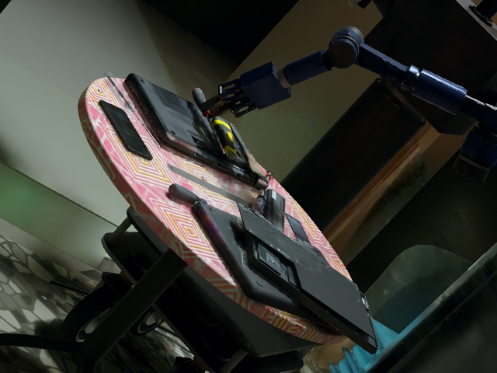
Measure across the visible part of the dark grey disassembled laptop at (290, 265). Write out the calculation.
Actual span ~ 32.8 cm
Endpoints: (243, 231), (374, 327)
Apparent span = sqrt((374 - 243)**2 + (327 - 231)**2) = 162 px
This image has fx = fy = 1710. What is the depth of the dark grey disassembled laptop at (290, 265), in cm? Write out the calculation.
Depth = focal length * actual span / apparent span = 1710 * 32.8 / 162 = 346.2 cm
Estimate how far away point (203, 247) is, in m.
3.29
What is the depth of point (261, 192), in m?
3.80
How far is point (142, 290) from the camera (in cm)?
365.1
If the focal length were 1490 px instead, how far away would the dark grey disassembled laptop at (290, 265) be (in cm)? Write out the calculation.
Depth = focal length * actual span / apparent span = 1490 * 32.8 / 162 = 301.7 cm
